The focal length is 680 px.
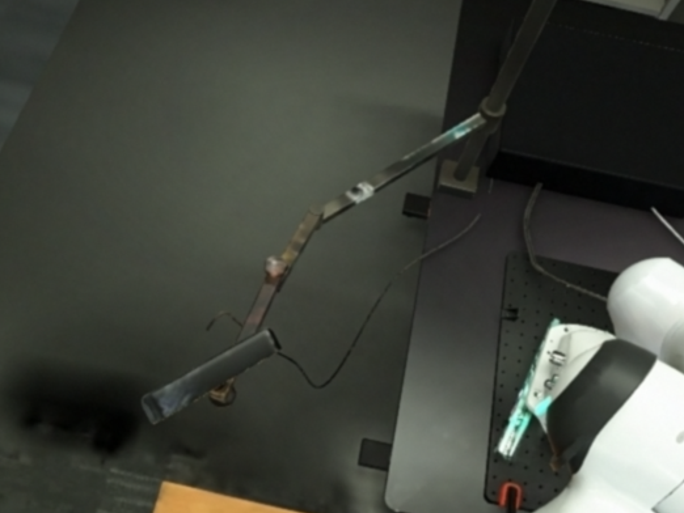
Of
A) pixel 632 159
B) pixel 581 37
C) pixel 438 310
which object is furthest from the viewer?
pixel 581 37

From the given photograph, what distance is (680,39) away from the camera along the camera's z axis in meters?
1.609

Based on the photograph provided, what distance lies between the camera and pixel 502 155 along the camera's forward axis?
4.280 ft

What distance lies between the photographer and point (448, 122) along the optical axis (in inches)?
56.35

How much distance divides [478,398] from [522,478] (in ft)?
0.478

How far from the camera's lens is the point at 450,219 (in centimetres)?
132.6

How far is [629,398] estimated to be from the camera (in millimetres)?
519

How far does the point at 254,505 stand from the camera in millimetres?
1050

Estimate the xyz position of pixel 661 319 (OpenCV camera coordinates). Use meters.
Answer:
(0.364, 0.074, 0.797)

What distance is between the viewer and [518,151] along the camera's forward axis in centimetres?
129.9

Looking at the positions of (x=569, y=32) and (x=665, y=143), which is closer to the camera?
(x=665, y=143)

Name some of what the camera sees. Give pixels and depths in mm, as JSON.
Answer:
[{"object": "black computer", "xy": [586, 118], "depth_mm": 1352}]

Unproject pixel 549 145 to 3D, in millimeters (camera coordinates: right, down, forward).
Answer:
(387, -207, 1312)

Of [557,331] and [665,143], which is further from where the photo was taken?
[665,143]

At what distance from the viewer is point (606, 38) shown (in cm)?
145.3

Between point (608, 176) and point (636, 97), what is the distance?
202 mm

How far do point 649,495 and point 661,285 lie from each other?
1.165ft

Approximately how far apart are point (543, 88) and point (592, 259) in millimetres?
350
